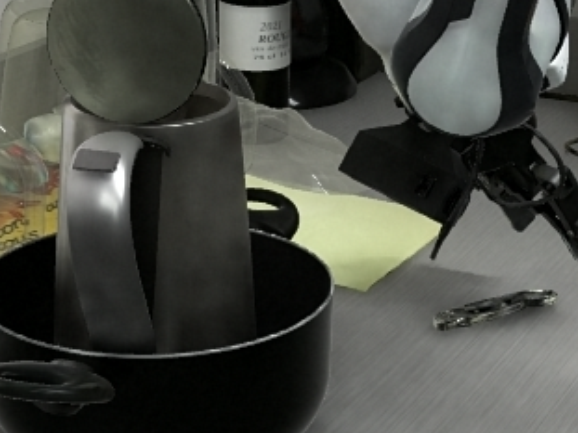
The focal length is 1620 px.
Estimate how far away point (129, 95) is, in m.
1.02
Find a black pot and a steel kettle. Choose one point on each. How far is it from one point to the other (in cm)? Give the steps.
Black pot: pixel (138, 402), depth ≈ 101.3 cm
Steel kettle: pixel (142, 54), depth ≈ 100.5 cm
Gap across the image ≈ 21.6 cm
Depth gap = 101.3 − 100.5 = 0.8 cm
Distance = √(gap across the image² + depth gap²) = √(21.6² + 0.8²) = 21.6 cm
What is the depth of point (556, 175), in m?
1.22
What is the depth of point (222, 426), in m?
1.04
